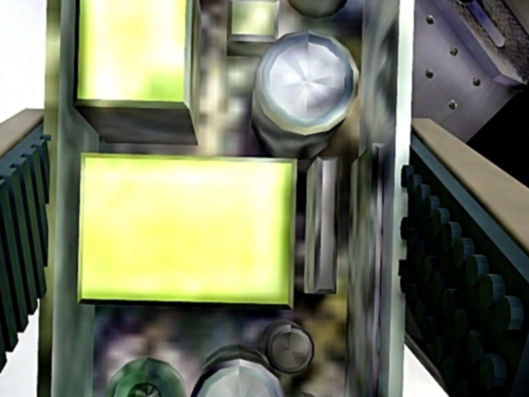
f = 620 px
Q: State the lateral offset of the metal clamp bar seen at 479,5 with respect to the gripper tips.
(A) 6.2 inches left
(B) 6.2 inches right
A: (B) 6.2 inches right
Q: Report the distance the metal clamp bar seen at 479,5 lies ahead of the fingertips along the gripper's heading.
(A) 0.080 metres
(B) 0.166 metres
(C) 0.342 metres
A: (C) 0.342 metres
